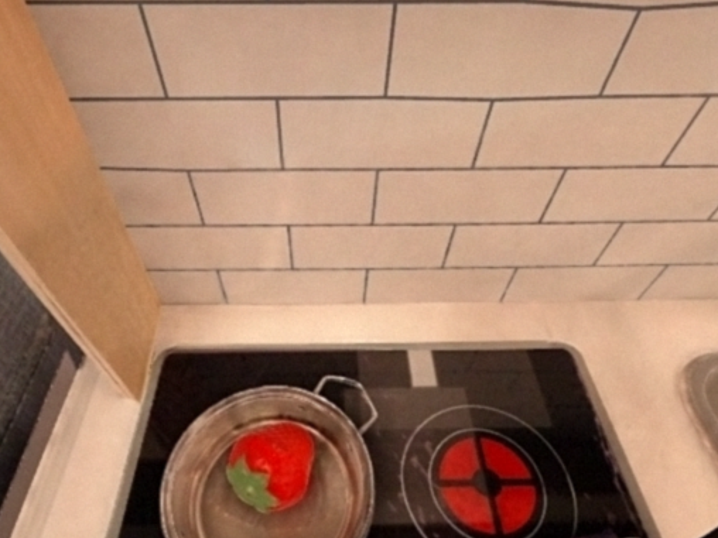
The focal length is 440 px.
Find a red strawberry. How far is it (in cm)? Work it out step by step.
Pixel: (255, 468)
Edge pixels: (231, 484), (313, 452)
Span in the image = sqrt((313 - 231)^2 + (484 - 452)^2) = 88 px
Real span ≈ 4.2 cm
Distance = focal length * real span / span in the image = 440 * 4.2 / 88 = 21.0 cm
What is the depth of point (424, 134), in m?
0.214
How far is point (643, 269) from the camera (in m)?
0.293
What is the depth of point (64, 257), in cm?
19.1
